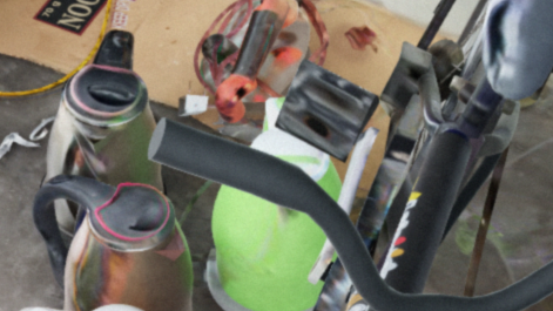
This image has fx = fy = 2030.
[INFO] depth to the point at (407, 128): 228 centimeters.
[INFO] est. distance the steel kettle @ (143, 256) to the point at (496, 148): 45 centimeters.
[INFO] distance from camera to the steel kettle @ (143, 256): 231 centimeters.
